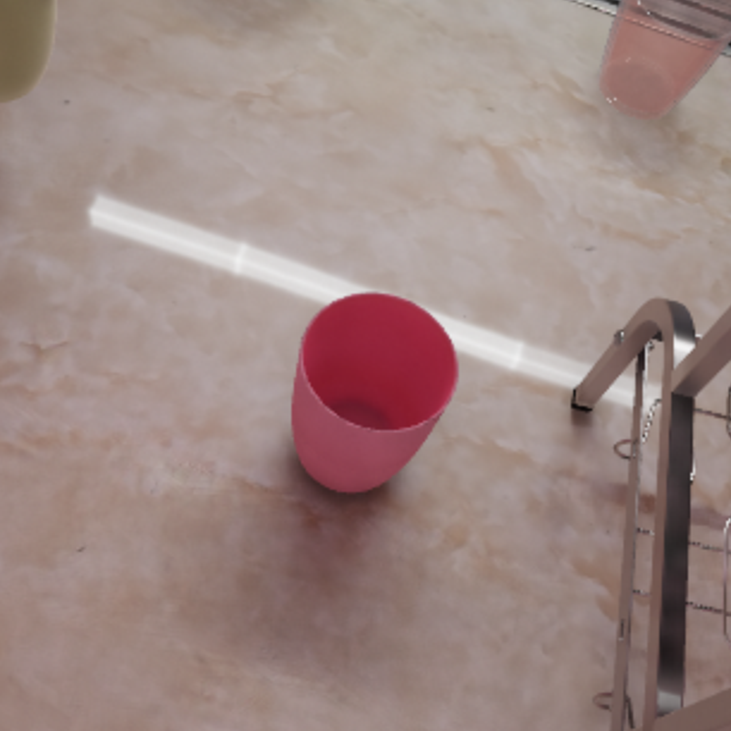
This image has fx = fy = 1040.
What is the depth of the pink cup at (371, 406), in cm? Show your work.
Real size ≈ 10.8 cm
Endpoints: (357, 491), (390, 294)
Size in pixels = sqrt((390 - 357)^2 + (491 - 294)^2) = 200 px
Depth = focal length * real size / size in pixels = 1040 * 10.8 / 200 = 56.2 cm
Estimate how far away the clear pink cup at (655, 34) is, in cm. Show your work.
Real size ≈ 7.6 cm
Endpoints: (614, 18), (716, 59)
Size in pixels = sqrt((716 - 614)^2 + (59 - 18)^2) = 110 px
Depth = focal length * real size / size in pixels = 1040 * 7.6 / 110 = 71.9 cm
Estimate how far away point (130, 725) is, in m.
0.498
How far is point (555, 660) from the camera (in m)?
0.559
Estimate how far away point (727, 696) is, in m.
0.346
